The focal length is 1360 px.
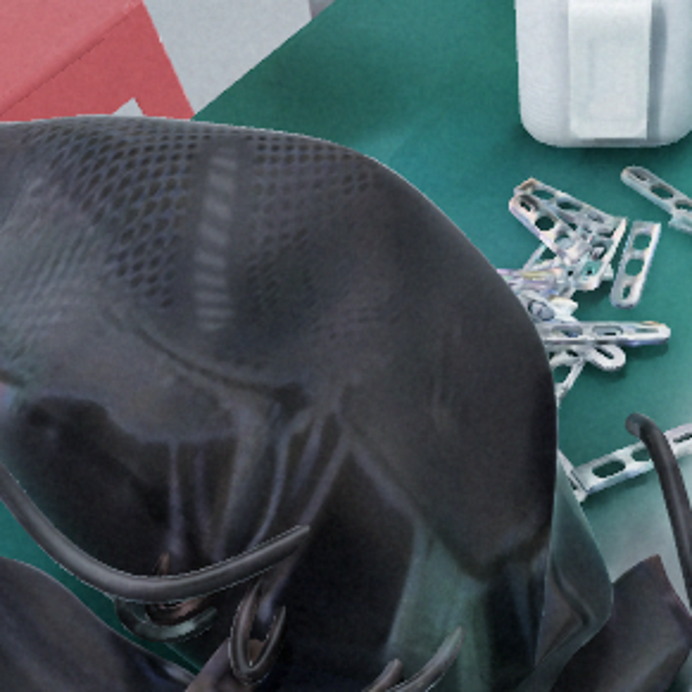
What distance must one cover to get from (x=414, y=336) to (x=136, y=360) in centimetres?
7.5

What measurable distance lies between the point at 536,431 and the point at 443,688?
0.240 ft

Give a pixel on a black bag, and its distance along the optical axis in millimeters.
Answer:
(234,436), 345 millimeters

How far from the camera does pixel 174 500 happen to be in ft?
1.110

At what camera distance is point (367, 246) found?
38.0 centimetres

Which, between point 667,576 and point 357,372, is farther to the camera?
point 667,576

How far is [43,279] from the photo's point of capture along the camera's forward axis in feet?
1.309

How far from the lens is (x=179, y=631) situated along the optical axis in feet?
1.069

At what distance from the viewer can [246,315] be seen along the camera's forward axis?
371 mm

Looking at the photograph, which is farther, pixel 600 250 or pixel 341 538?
pixel 600 250

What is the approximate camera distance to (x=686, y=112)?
1.662ft

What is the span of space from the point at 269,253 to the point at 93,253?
0.051 meters

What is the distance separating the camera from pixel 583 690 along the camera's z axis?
340mm

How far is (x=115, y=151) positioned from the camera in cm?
41.4

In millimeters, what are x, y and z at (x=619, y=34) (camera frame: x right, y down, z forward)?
(95, -108, 472)

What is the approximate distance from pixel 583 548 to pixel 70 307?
0.516ft

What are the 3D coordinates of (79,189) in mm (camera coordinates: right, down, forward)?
(-78, -46, 411)

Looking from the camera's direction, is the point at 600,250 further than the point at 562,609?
Yes
